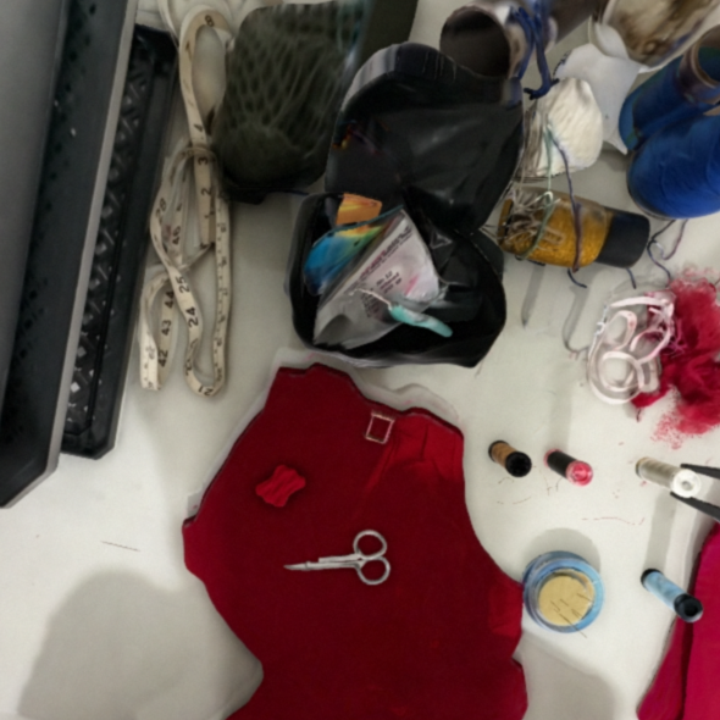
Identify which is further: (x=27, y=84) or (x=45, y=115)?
(x=45, y=115)

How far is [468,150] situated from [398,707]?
0.433 metres

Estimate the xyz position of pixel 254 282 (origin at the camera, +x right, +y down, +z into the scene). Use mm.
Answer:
(-90, -66, 478)

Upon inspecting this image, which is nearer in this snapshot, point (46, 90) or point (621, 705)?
point (46, 90)

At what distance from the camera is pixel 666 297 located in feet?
1.554

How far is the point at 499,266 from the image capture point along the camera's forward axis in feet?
1.361

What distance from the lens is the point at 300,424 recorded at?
0.462 metres

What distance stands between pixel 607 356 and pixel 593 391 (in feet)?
0.101

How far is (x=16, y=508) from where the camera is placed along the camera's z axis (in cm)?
48.0

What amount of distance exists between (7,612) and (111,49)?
463mm

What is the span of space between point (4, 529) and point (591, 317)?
1.762 ft

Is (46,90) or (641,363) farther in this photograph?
(641,363)

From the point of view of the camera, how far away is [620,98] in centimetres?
45.1

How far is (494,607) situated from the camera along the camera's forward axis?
1.567 feet

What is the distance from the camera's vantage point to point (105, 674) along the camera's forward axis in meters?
0.483

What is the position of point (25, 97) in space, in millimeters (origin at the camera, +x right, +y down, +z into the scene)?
(-215, -169, 358)

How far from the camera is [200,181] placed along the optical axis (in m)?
0.468
